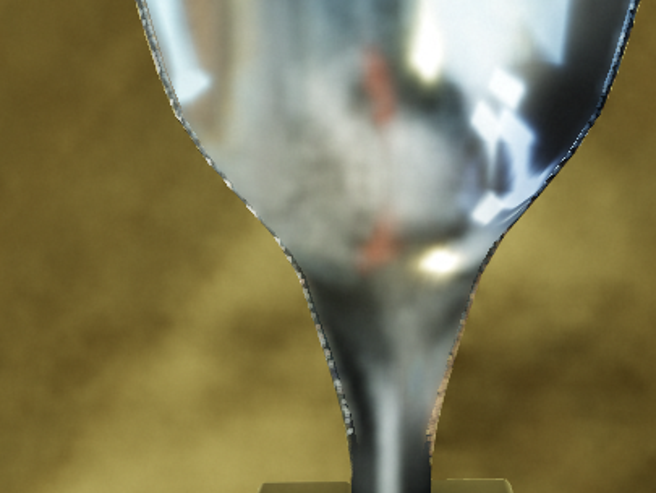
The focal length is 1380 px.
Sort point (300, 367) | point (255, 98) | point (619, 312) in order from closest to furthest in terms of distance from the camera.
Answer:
point (255, 98), point (300, 367), point (619, 312)

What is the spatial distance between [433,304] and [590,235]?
165 mm

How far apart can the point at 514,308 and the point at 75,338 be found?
0.267 ft

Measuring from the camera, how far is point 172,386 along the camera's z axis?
0.761ft

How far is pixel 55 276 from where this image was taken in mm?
214

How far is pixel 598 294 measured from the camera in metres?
0.26

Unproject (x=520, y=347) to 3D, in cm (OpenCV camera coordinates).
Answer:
(3.6, 1.9, 25.9)

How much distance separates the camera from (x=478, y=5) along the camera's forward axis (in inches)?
3.63

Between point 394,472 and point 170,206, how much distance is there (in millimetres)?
126

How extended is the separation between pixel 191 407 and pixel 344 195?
5.82 inches

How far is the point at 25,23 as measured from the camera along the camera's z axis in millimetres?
194

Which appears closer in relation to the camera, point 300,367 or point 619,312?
point 300,367

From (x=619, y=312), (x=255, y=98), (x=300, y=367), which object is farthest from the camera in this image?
(x=619, y=312)

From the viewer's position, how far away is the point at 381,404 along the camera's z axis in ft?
0.31

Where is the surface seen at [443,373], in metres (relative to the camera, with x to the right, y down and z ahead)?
(0.008, 0.009, 0.094)

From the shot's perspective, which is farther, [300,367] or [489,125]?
[300,367]

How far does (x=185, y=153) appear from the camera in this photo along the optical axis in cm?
21.3

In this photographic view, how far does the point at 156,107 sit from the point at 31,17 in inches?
0.91

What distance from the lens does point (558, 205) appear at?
24.6 cm

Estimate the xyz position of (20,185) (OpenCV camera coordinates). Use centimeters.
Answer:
(-4.5, -0.9, 20.5)

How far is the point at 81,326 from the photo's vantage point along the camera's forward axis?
0.22 meters

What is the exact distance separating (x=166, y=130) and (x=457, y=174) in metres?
0.12

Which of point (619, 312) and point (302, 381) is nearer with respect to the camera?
point (302, 381)
